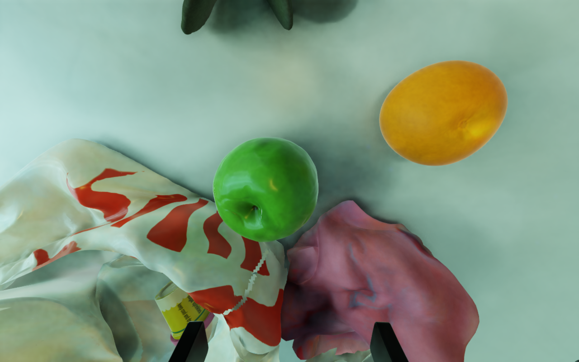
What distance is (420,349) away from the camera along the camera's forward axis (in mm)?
148

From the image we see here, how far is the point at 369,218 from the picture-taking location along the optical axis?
19.6cm

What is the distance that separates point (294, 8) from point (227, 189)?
5.76 inches

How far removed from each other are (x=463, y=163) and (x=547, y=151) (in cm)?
8.0

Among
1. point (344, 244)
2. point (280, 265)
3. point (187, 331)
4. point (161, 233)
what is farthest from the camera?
point (280, 265)

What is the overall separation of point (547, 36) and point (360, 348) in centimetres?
33.7

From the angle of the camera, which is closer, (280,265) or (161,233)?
(161,233)

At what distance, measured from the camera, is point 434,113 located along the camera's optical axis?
0.11 meters

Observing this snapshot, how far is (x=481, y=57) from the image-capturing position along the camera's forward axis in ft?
0.51

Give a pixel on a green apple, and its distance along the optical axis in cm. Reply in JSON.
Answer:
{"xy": [263, 202], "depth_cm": 11.0}

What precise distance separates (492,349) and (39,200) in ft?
2.03

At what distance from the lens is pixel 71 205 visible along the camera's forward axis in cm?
17.2

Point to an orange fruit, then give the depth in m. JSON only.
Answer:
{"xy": [424, 130], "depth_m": 0.119}

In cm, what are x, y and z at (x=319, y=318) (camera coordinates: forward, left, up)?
(20.4, -3.3, -15.1)

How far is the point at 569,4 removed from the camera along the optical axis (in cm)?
14.3

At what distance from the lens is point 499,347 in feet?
0.98

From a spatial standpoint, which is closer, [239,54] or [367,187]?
[239,54]

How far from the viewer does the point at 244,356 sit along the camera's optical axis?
0.481 ft

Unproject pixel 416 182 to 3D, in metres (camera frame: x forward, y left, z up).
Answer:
(0.195, -0.133, -0.002)
